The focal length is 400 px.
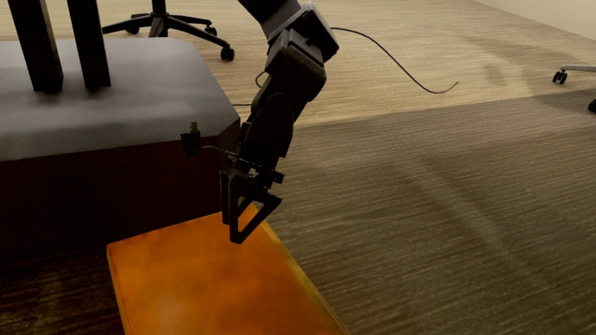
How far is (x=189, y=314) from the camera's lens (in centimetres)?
52.9

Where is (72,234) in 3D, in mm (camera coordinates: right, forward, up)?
(-412, 728, -122)

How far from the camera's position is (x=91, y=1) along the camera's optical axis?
2.516 feet

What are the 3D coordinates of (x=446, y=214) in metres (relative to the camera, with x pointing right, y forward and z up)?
(0.380, 1.019, -0.121)

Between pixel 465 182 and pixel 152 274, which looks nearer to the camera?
pixel 152 274

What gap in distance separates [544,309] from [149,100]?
2.977 feet

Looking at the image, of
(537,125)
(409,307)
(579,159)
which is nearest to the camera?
(409,307)

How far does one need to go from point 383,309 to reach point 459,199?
0.46 meters

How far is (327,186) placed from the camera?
1.07 metres

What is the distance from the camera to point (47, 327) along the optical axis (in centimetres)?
66.9

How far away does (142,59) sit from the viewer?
3.329ft

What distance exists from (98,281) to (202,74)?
0.51 metres

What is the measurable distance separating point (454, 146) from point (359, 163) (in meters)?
0.37

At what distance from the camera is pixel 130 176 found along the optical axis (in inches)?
28.00

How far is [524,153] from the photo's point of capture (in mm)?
1328

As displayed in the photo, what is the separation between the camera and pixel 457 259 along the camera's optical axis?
2.925 feet

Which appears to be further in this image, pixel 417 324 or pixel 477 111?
pixel 477 111
